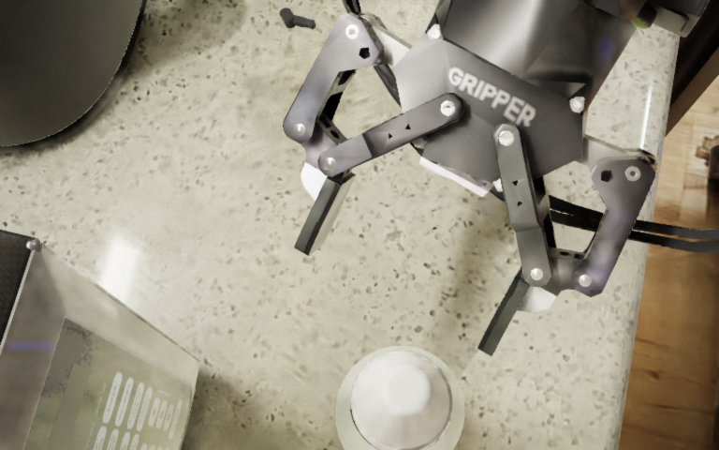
larger camera distance the surface at (676,171) or the surface at (325,52):
The surface at (676,171)
more distant: the surface at (81,442) or the surface at (286,22):
The surface at (286,22)
dist the surface at (676,171) to the surface at (81,442):
128.6cm
distant one of the surface at (263,142), the surface at (8,446):
The surface at (263,142)
